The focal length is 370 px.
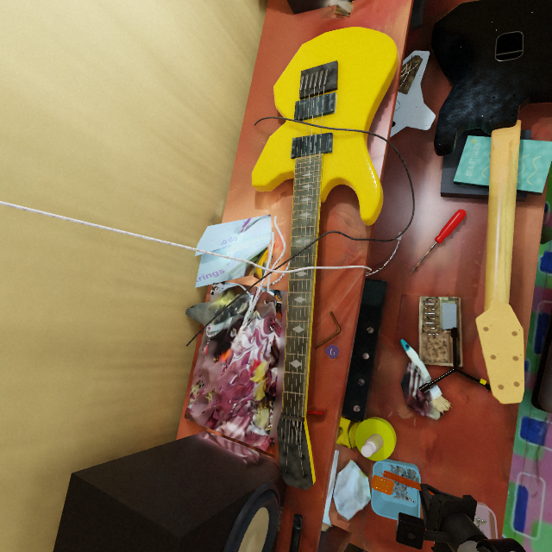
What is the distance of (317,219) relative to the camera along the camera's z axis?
27.03 inches

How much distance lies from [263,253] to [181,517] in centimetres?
48.4

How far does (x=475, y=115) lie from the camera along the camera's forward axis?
2.684ft

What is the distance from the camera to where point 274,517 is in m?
0.63

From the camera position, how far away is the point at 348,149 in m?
0.69

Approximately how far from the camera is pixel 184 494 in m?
0.51

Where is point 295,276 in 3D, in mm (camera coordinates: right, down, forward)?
(36, 1, 684)

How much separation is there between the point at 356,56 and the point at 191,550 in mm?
856

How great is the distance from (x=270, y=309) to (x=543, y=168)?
648 mm

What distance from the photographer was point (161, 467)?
1.897 ft

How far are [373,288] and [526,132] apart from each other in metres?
0.48

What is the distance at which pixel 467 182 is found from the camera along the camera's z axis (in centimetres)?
84.3

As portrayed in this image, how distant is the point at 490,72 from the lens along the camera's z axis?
83.3 centimetres

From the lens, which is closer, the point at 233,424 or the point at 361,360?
the point at 233,424

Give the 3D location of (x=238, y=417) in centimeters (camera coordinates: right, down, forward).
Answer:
(-7.4, 27.7, 72.7)

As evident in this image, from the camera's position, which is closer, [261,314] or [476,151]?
[261,314]

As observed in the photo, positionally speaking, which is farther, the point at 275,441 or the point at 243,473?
the point at 275,441
